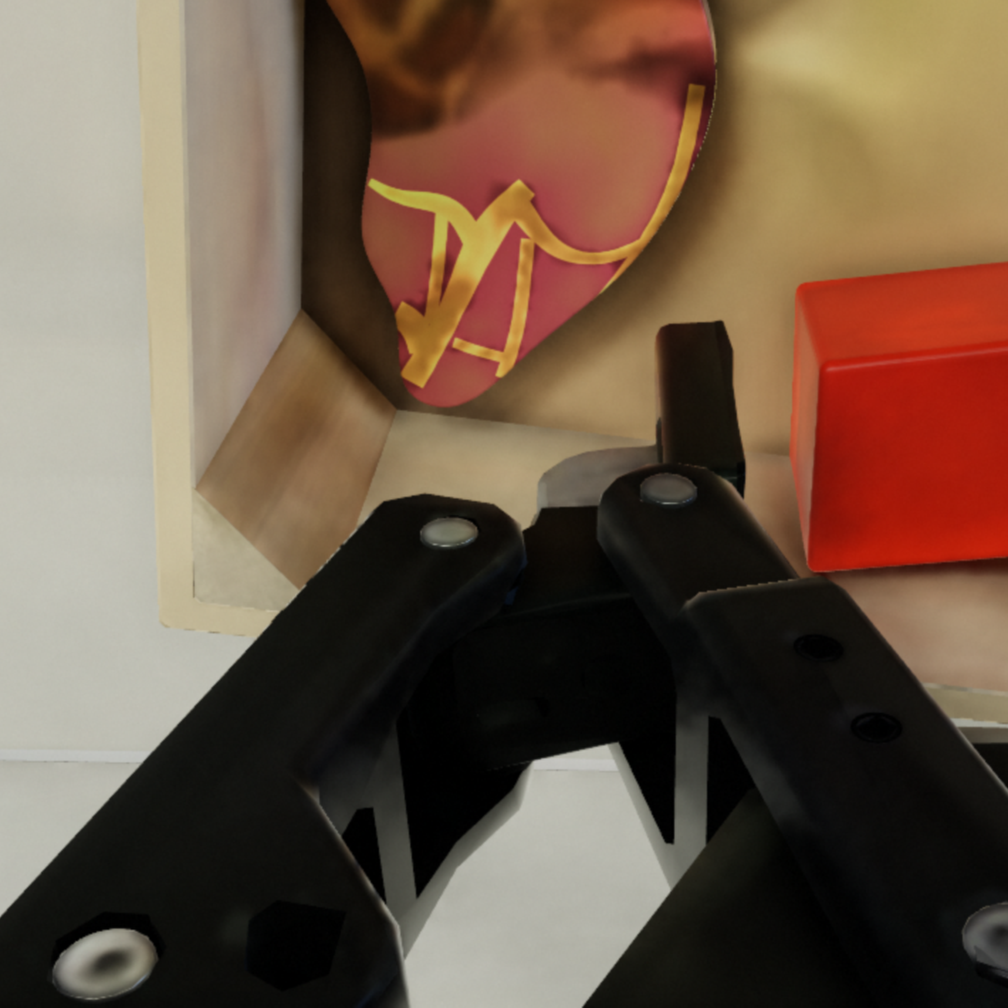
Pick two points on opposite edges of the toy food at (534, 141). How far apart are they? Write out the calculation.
True span ≈ 4.6 cm
Endpoints: (367, 174), (712, 107)
Span in the image = sqrt((712 - 367)^2 + (174 - 107)^2) = 351 px
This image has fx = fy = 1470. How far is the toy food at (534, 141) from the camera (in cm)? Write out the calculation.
Distance = focal length * true span / span in the image = 1470 * 4.6 / 351 = 19.3 cm
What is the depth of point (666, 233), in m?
0.21
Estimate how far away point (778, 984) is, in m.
0.08
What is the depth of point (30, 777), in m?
0.26
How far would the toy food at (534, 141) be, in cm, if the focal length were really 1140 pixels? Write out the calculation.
Distance = focal length * true span / span in the image = 1140 * 4.6 / 351 = 14.9 cm
